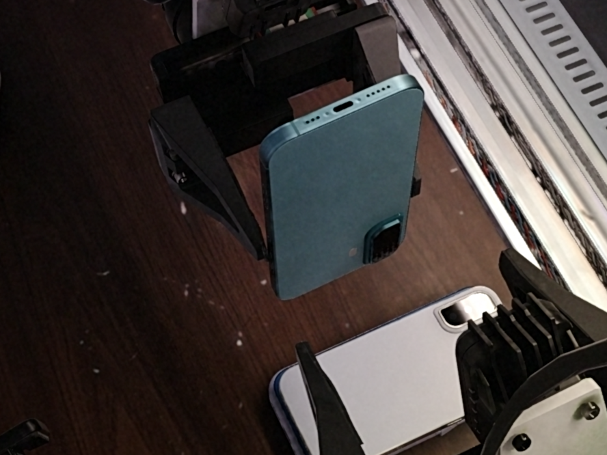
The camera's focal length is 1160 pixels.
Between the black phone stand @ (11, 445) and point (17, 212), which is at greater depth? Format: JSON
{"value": "point (17, 212)"}
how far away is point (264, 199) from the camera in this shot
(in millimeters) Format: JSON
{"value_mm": 481}
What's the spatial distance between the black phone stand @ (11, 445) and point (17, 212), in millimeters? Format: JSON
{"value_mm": 321}
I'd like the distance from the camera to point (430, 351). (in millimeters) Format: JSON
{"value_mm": 690}
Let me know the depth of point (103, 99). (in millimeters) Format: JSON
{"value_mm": 812}
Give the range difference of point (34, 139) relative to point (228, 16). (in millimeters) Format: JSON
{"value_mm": 308}
